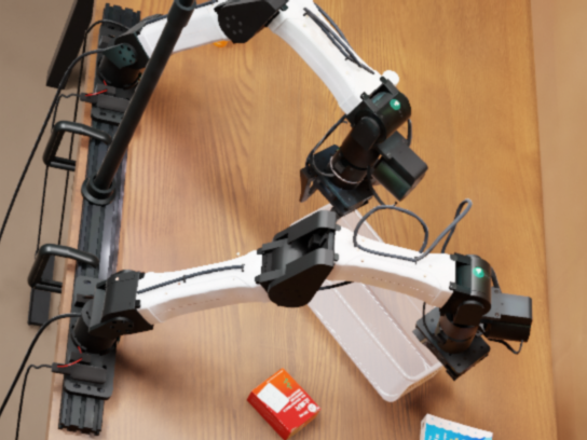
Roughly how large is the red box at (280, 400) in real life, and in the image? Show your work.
Real span ≈ 9.1 cm
Endpoints: (263, 382), (304, 426)
Apparent span = √((304 - 263)² + (426 - 382)²) = 60 px
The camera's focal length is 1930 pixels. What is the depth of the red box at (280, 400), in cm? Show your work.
Distance = focal length · real span / apparent span = 1930 · 9.1 / 60 = 292.7 cm
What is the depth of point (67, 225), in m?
3.86
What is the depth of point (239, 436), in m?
2.87
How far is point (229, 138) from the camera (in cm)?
317.3
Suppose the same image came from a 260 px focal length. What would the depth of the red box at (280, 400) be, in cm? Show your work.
Distance = focal length · real span / apparent span = 260 · 9.1 / 60 = 39.4 cm
